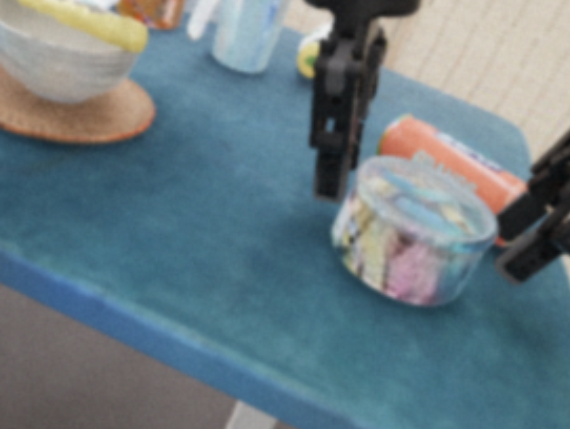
### What's the spatial distance between the surface at (255,400) and the round tub near (377,247)?
Roughly 12.8 centimetres.

### Out of the round tub near (377,247) and the surface at (175,55), which is closer in?
Looks like the round tub near (377,247).

### Work out how far the light blue cup near (236,36) is from the camera's viewpoint.
It's about 63.0 centimetres away.

### Say the depth of the lumpy yellow stick near (89,22).
The camera is 41.4 centimetres from the lumpy yellow stick near (89,22).

